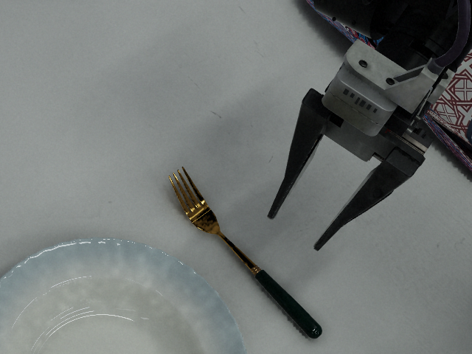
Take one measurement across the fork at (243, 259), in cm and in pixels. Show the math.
Actual size ~ 17.8 cm
Edge pixels: (176, 181), (311, 338)
Apparent size = sqrt((311 - 176)**2 + (338 - 181)**2) = 207 px
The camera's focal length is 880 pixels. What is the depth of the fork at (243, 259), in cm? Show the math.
Distance = focal length * actual size / apparent size = 880 * 17.8 / 207 = 75.7 cm
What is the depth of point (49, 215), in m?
0.743
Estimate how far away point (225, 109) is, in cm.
85.8
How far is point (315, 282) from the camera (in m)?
0.773
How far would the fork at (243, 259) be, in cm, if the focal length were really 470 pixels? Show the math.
Distance = focal length * actual size / apparent size = 470 * 17.8 / 207 = 40.4 cm
